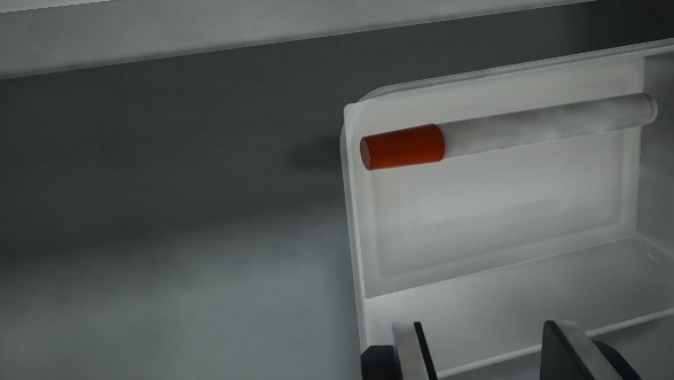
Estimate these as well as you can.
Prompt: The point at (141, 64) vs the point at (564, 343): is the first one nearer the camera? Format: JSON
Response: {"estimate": false}

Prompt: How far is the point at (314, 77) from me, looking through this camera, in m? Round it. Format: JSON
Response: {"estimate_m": 0.28}

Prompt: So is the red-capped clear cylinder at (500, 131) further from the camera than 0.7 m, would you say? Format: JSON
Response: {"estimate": false}

